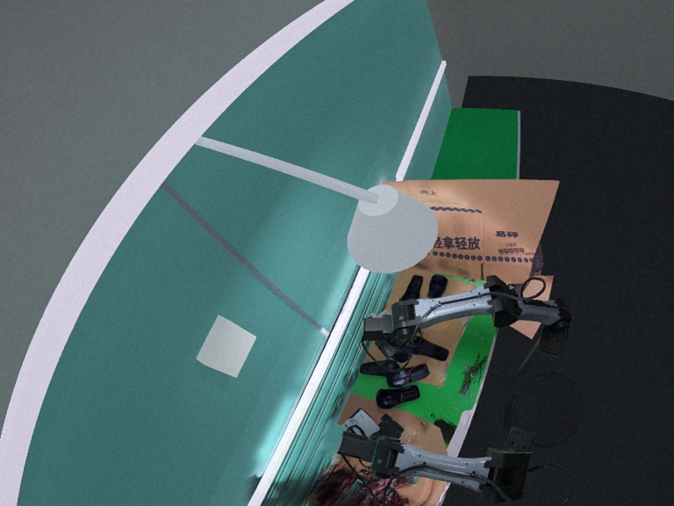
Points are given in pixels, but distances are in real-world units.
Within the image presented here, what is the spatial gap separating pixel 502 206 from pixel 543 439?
929mm

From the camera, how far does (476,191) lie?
77.2 cm

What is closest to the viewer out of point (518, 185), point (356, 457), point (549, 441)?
point (356, 457)

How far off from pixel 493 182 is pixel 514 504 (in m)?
0.712

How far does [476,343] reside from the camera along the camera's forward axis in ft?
3.030

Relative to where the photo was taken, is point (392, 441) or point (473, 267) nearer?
point (392, 441)

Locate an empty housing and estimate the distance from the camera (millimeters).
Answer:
(393,396), 933 millimeters

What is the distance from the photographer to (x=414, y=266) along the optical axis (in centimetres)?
116.1

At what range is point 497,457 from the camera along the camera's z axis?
38.6 cm

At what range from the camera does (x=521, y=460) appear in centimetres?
39.2

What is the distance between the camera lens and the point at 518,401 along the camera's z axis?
100.4 cm

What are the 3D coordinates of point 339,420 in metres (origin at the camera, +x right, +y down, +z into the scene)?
(0.007, 0.567, 0.953)

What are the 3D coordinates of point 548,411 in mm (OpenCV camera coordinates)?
(838, 629, 924)

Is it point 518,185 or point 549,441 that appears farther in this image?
point 549,441

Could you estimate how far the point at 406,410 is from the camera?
35.17 inches

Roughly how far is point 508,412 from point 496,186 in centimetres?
125.0

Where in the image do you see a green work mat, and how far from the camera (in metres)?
(426, 408), 0.874 metres

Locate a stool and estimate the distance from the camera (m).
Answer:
(547,401), 0.949 m

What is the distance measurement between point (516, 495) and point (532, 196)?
2.270 ft

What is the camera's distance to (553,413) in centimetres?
91.0
